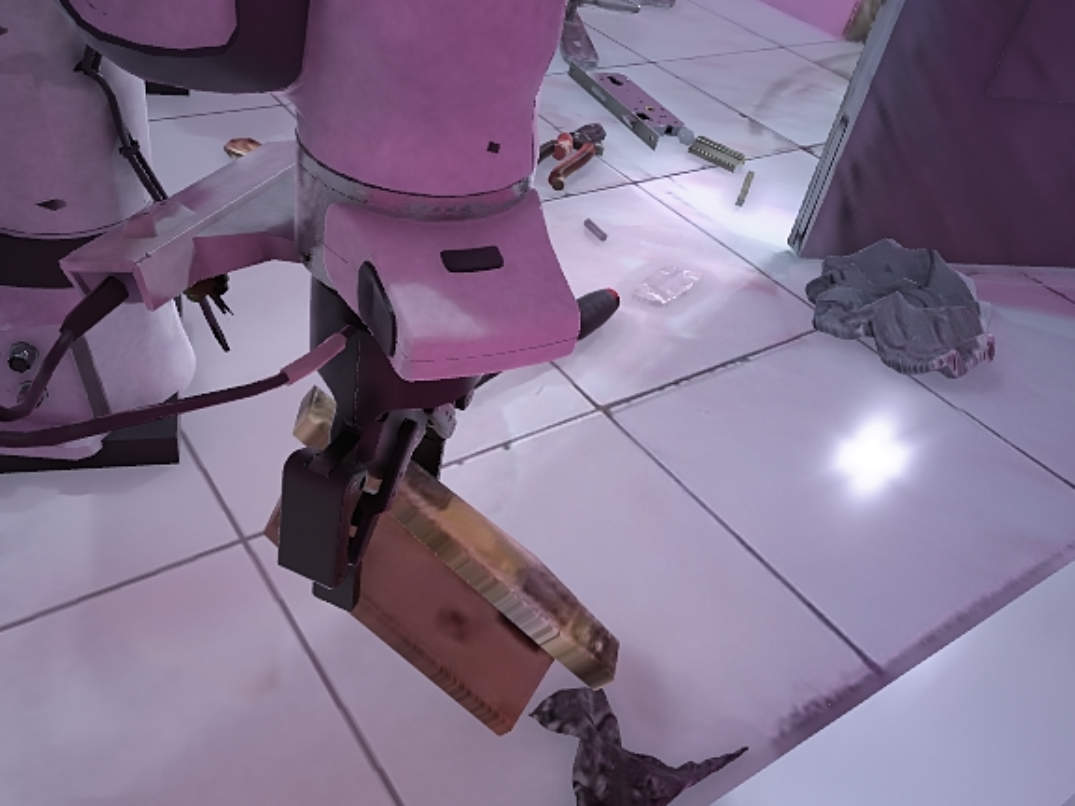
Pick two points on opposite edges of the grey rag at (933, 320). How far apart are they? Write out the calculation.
True size ≈ 18.4 cm
Opposite edges: (823, 262), (994, 352)
Size in the image = √((994 − 823)² + (352 − 262)²) = 193 px
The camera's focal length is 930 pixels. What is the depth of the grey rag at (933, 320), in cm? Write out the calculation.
Depth = focal length × true size / size in the image = 930 × 18.4 / 193 = 88.7 cm
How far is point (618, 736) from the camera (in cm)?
50.6
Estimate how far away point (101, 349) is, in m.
0.576
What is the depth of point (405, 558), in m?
0.465
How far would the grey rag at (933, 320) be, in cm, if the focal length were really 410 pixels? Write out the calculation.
Depth = focal length × true size / size in the image = 410 × 18.4 / 193 = 39.1 cm
